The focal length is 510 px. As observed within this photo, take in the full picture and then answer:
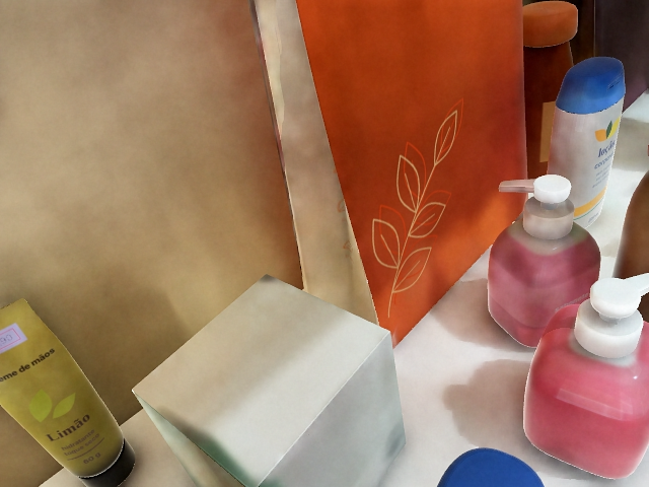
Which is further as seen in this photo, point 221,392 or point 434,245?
point 434,245

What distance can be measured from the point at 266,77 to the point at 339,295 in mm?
173

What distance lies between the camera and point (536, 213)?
30.5cm

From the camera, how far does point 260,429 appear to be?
21.8 centimetres

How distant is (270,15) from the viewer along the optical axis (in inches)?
10.45

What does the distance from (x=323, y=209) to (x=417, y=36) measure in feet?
0.403

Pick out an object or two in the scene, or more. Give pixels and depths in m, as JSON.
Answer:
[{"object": "yellow cosmetic tube", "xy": [42, 384], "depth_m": 0.269}, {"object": "white bottle", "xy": [588, 98], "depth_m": 0.357}, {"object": "pink pump bottle", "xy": [526, 259], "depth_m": 0.311}]

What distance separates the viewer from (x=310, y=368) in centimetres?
23.9

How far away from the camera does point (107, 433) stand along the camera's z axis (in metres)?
0.305

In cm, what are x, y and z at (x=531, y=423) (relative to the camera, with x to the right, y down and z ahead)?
(11.4, 9.9, 27.8)

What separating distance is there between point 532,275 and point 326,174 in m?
0.143

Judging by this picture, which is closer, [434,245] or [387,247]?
[387,247]

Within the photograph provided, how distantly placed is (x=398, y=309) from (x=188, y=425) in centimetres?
17.9

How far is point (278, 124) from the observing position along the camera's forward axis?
0.996 ft

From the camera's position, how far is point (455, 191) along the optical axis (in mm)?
380

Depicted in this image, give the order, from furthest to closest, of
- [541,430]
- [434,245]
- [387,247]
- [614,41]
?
1. [614,41]
2. [434,245]
3. [387,247]
4. [541,430]

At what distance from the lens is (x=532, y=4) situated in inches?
17.38

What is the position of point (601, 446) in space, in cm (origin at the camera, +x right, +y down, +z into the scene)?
(13.9, 10.2, 25.4)
